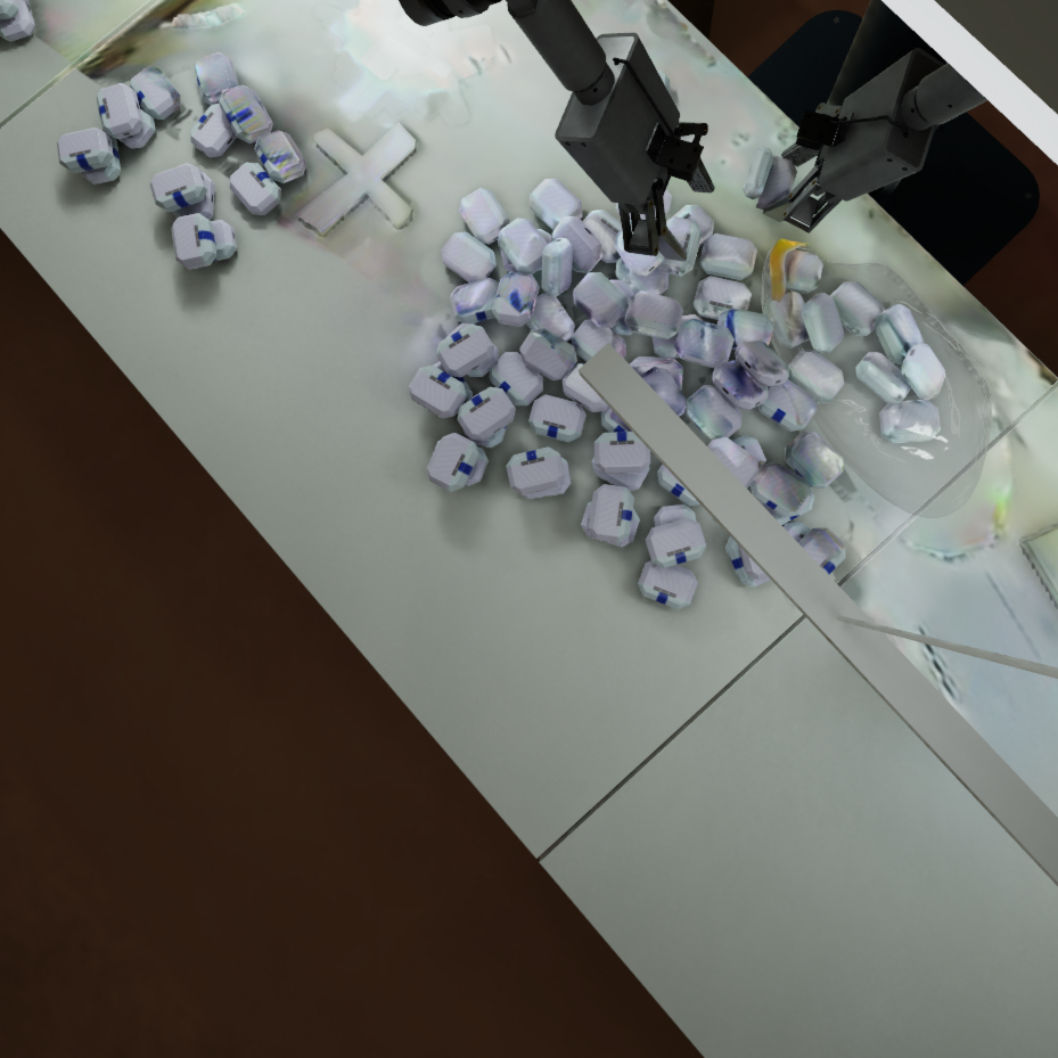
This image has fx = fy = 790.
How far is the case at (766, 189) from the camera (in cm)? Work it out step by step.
Real size ≈ 5.9 cm
Edge pixels: (760, 209), (778, 156)
Size in pixels = sqrt((778 - 760)^2 + (209 - 156)^2) = 56 px
Distance from the camera = focal length * real size / size in pixels = 790 * 5.9 / 56 = 83.2 cm
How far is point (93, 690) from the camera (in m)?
1.632
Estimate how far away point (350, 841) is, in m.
1.573
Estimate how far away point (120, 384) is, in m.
1.691
